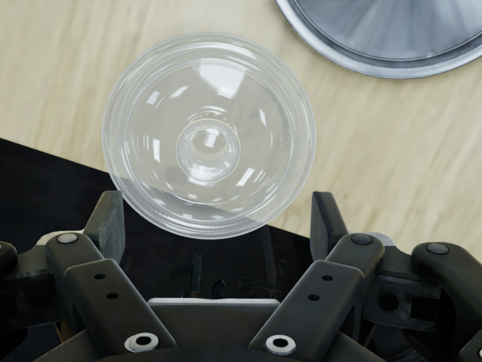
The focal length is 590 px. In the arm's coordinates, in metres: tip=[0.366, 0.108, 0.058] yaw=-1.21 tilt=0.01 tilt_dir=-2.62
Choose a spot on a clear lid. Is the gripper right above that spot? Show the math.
Clear lid: at (204, 167)
Spot straight below the gripper: (219, 179)
Offset right in the picture ≈ -0.005 m
Offset up in the picture ≈ 0.005 m
Picture right, in the arm's axes = (cos(yaw), sin(yaw)) = (cos(-1.21), sin(-1.21)) = (0.353, -0.936)
Picture up, in the arm's axes = (-sin(yaw), cos(yaw)) = (0.936, 0.353)
Move = offset right · picture right + offset up · picture up = -0.005 · (0.353, -0.936) + 0.005 · (0.936, 0.353) = (0.003, 0.006) m
Goal = tip + move = (0.366, 0.108) + (0.003, 0.006) = (0.369, 0.114) m
Distance to move = √(0.003² + 0.006²) = 0.007 m
Lined up (within 0.02 m)? 0.007 < 0.02, so yes
